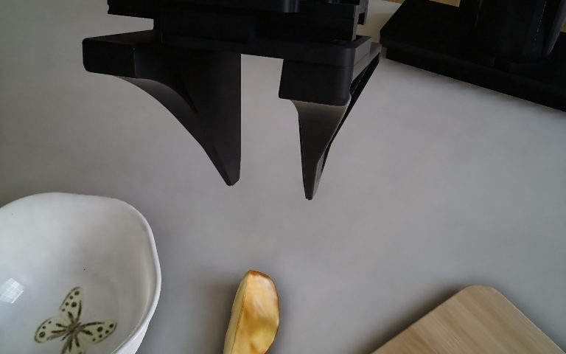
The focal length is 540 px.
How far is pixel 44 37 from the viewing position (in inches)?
19.94

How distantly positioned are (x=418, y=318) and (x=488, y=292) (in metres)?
0.041

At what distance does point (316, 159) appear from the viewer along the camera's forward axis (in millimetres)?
230

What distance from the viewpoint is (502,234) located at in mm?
331

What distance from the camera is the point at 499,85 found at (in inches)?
16.35

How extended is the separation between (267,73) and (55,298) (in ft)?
0.791

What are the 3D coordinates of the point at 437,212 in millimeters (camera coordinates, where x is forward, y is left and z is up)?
(345, -99, -22)

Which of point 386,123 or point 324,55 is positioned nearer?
point 324,55

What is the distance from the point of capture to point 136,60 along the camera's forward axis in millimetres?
172

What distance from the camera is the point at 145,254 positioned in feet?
0.901

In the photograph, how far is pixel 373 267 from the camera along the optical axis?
32.1 centimetres

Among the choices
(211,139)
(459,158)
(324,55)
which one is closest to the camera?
(324,55)

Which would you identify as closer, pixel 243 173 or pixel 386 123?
pixel 243 173

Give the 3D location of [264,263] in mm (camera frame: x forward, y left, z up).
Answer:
(327, 11, -52)

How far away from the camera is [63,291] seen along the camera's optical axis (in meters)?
0.312

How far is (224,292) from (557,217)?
21.1 cm

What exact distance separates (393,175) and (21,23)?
395 mm
